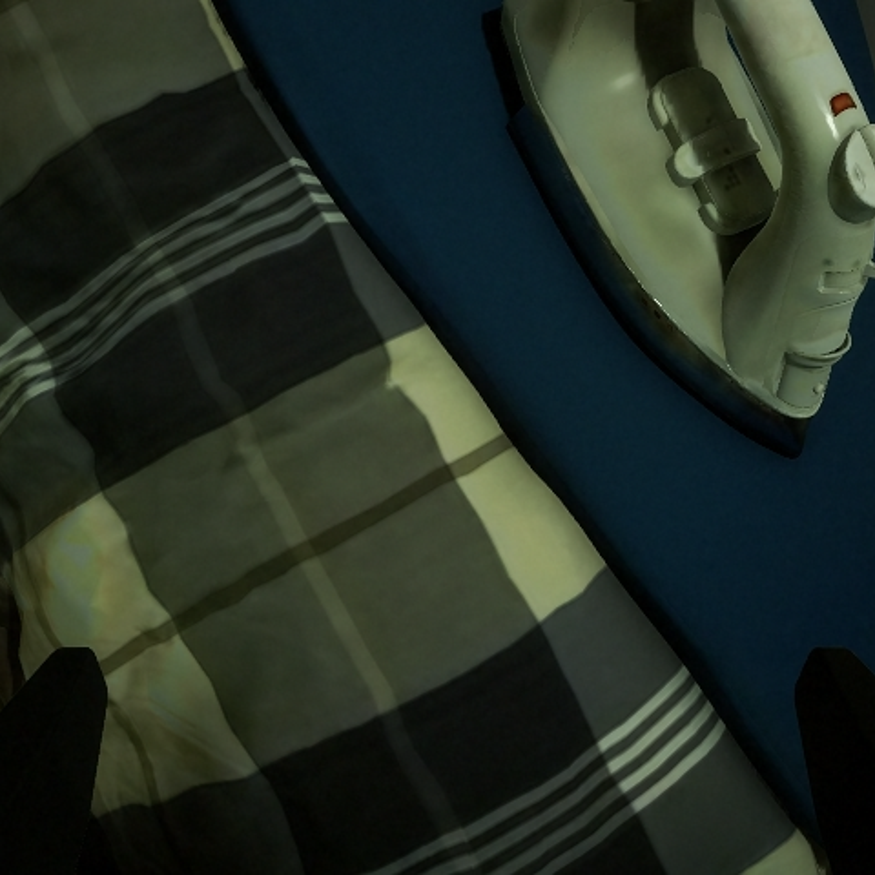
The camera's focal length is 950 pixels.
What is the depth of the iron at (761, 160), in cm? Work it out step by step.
Physical size: about 13.6 cm
Edge pixels: (583, 269), (860, 101)
Size in the image = sqrt((860 - 583)^2 + (269 - 101)^2) = 324 px
Distance from the camera = focal length * physical size / size in the image = 950 * 13.6 / 324 = 39.9 cm
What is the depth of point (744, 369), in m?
0.426
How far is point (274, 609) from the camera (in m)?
0.432
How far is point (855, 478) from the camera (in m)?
0.470
